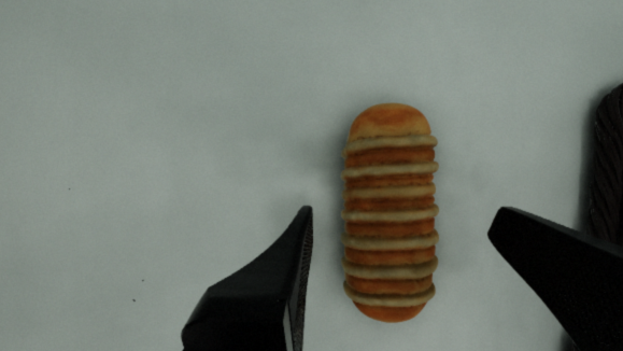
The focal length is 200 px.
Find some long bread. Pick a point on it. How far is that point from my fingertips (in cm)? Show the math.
Where the fingertips would meet: at (403, 219), depth ≈ 11.3 cm
Long bread: at (390, 150), depth ≈ 12.5 cm
Forward = object depth − fingertip depth = 12.5 − 11.3 = 1.2 cm
Right of the fingertips ≈ -0.3 cm
Down from the fingertips ≈ -4.0 cm
Straight-line distance = √(forward² + right² + down²) = √(1.2² + (-0.3)² + (-4.0)²) = 4.2 cm
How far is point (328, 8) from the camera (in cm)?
16.0
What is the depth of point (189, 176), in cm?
16.5
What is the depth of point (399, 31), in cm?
15.8
